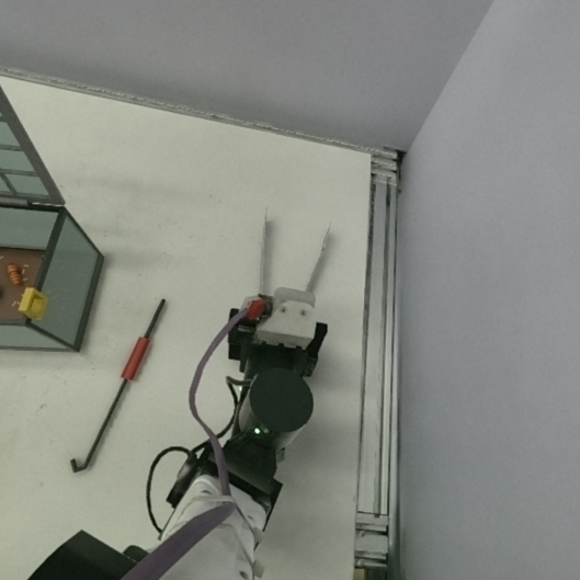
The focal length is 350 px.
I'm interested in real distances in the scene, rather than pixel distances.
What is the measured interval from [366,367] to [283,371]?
0.833 ft

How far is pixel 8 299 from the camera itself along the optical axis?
19.08 inches

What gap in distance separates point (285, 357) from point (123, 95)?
2.062 ft

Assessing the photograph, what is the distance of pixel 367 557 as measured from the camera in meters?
0.441

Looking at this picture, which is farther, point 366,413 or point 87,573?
point 366,413

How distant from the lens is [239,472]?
0.329 metres

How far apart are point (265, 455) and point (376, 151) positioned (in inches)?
24.75

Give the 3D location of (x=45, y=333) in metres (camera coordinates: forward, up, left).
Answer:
(0.402, -0.049, 0.268)

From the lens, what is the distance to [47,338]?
41.5 cm

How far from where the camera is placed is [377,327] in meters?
0.560

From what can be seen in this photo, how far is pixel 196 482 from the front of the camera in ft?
0.880

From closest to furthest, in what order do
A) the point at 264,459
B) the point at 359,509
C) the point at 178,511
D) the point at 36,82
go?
1. the point at 178,511
2. the point at 264,459
3. the point at 359,509
4. the point at 36,82

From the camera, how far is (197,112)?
703mm

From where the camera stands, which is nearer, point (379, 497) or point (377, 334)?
point (379, 497)

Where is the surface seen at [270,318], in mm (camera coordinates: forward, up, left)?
(343, -28, 18)

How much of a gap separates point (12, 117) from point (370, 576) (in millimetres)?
667

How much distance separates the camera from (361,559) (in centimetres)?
43.3
